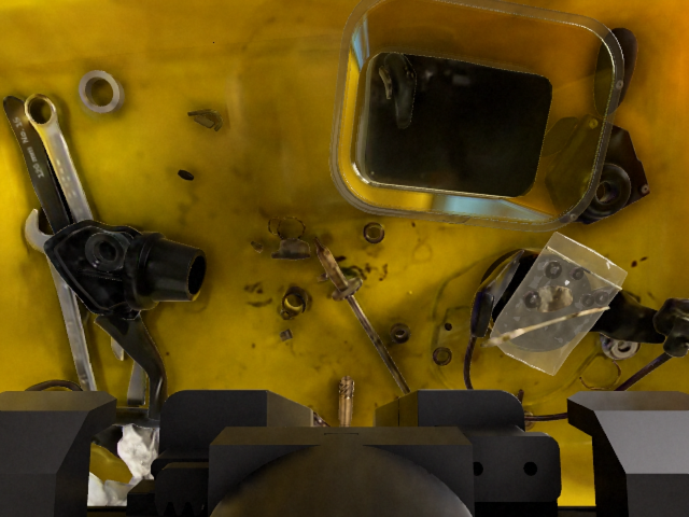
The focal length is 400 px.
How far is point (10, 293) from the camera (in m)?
0.195
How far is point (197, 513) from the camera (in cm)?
8.8
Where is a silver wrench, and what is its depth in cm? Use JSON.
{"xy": [62, 172], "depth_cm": 19.4}
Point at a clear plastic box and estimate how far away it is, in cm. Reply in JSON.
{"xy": [549, 131], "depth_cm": 18.6}
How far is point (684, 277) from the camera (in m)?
0.202
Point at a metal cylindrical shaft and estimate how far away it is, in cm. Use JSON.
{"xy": [346, 403], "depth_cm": 22.2}
